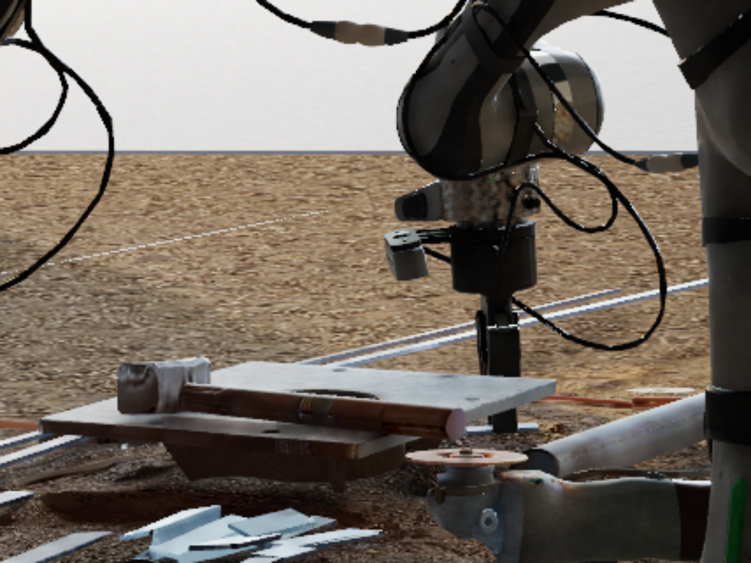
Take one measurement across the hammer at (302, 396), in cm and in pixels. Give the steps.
Real size ≈ 28.6 cm
Endpoints: (117, 382), (462, 409)
Apparent size = sqrt((462 - 117)^2 + (409 - 382)^2) = 346 px
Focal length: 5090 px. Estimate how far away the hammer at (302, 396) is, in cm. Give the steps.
Distance from the camera = focal length * real size / apparent size = 5090 * 28.6 / 346 = 420.7 cm
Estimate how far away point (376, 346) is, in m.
5.107
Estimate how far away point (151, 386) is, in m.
4.124
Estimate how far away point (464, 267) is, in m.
4.441
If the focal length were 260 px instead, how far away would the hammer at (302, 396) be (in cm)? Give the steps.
Distance from the camera = focal length * real size / apparent size = 260 * 28.6 / 346 = 21.5 cm
